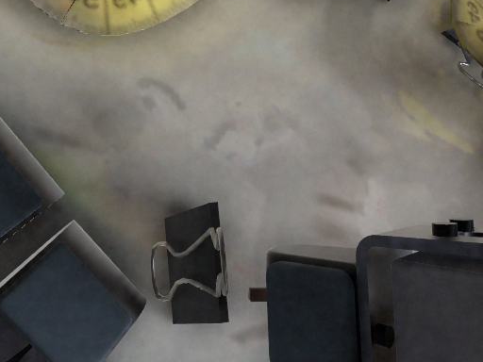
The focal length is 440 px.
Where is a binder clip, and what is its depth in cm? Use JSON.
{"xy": [189, 230], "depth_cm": 10.6}
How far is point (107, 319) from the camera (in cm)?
8.7
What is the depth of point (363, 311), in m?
0.08
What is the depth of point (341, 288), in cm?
7.7
